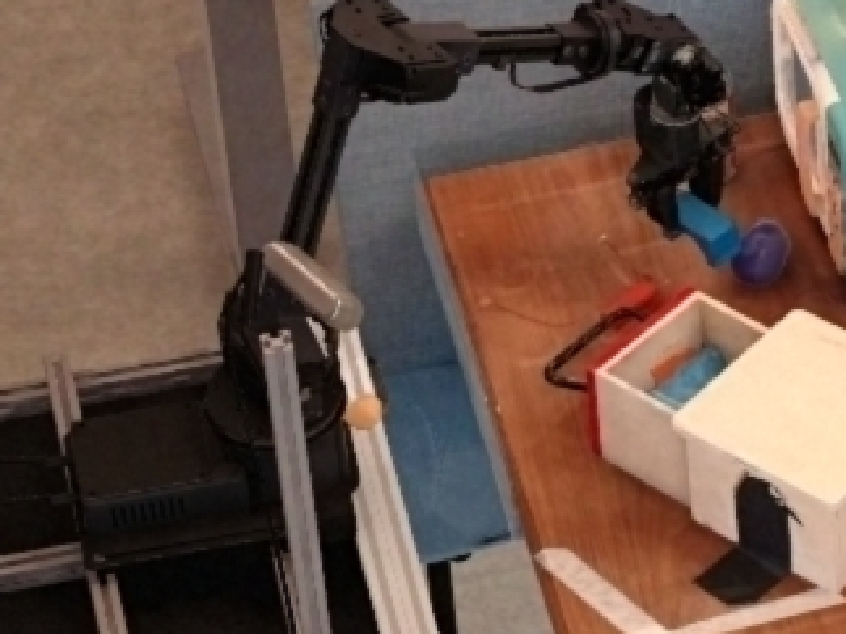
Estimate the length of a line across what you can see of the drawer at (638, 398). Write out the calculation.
True size ≈ 14.2 cm
Edge pixels: (605, 460), (696, 290)
Size in the image = √((696 − 605)² + (460 − 290)²) = 193 px
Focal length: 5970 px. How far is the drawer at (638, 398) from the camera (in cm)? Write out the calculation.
Depth = focal length × true size / size in the image = 5970 × 14.2 / 193 = 439.2 cm
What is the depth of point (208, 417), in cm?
431.9
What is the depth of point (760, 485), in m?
4.268
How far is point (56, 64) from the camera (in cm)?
581.6
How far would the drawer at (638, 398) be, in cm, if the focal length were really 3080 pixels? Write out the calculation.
Depth = focal length × true size / size in the image = 3080 × 14.2 / 193 = 226.6 cm
